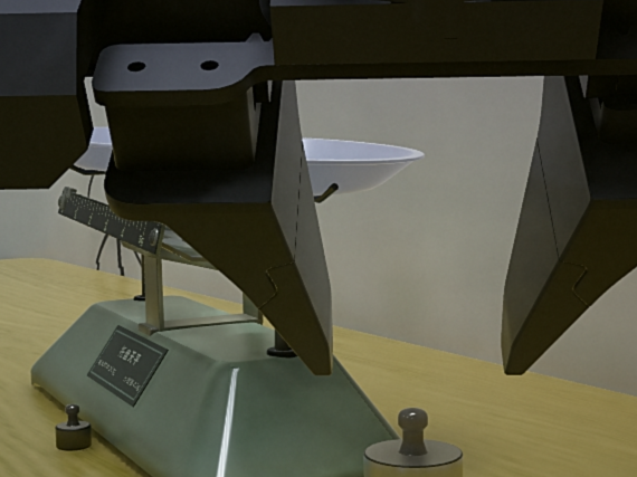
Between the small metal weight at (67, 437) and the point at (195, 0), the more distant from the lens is the small metal weight at (67, 437).
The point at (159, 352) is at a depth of 379 mm.
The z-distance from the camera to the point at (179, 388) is 353 mm.
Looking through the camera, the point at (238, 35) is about 204 mm away.
